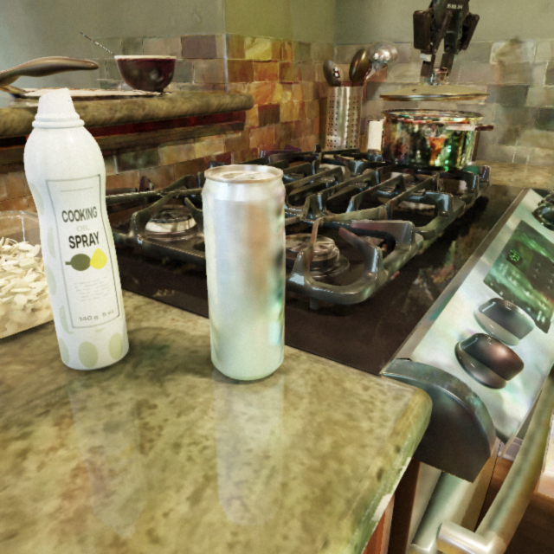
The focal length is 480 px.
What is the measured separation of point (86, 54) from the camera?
1.256 meters

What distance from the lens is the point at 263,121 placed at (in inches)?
46.21

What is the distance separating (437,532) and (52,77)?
143.6 centimetres

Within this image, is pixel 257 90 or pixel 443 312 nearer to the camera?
pixel 443 312

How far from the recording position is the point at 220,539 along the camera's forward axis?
9.59 inches

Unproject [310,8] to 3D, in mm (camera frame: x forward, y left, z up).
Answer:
(1271, -88, 707)

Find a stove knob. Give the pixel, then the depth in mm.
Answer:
(496, 361), 408 mm

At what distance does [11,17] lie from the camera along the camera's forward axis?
1.367 meters

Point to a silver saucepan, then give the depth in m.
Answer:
[421,136], 0.817 m

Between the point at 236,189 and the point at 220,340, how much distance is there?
0.376ft

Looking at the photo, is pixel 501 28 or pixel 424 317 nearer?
pixel 424 317

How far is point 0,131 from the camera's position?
0.606 meters

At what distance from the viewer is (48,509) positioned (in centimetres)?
26.0

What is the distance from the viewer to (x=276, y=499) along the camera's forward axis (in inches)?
10.51

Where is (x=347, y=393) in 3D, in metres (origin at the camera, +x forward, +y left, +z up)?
(0.355, -0.052, -0.086)

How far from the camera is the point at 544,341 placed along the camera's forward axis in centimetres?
51.8

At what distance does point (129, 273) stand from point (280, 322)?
0.258 meters

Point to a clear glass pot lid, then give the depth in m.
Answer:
(443,90), 0.806 m

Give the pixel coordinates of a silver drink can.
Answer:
(239, 288)

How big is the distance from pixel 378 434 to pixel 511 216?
0.586 m

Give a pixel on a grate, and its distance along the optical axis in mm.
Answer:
[406,231], 559 mm

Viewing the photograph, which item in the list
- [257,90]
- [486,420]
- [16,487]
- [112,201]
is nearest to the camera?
[16,487]
